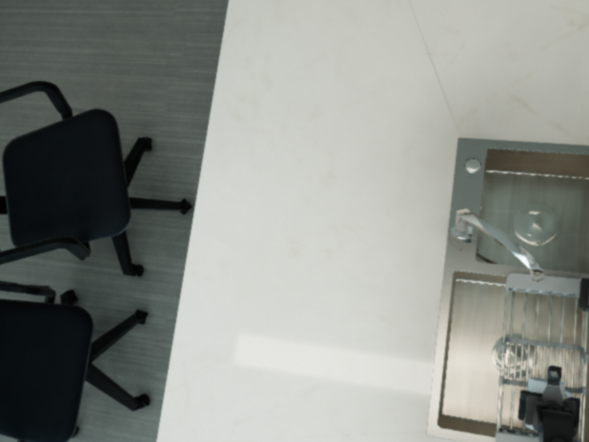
the metal dish rack at (523, 438) depth estimate (m) = 1.42
the sink faucet at (457, 240) depth estimate (m) = 1.43
point (338, 117) depth estimate (m) = 1.68
the chair at (42, 348) depth estimate (m) = 2.12
